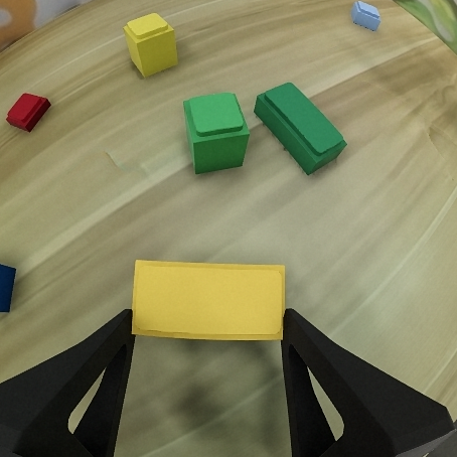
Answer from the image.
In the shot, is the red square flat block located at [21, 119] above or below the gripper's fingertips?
Above.
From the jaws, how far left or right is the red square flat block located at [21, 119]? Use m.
left by 0.156
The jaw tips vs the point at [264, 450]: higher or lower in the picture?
Higher.
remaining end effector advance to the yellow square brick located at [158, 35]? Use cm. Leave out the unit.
13.7
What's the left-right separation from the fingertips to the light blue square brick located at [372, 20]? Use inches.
right by 7.7
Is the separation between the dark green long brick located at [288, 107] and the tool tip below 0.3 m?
Yes.
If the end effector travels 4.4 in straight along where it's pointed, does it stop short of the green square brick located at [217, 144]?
No.
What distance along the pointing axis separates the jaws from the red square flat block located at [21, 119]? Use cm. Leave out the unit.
11.7
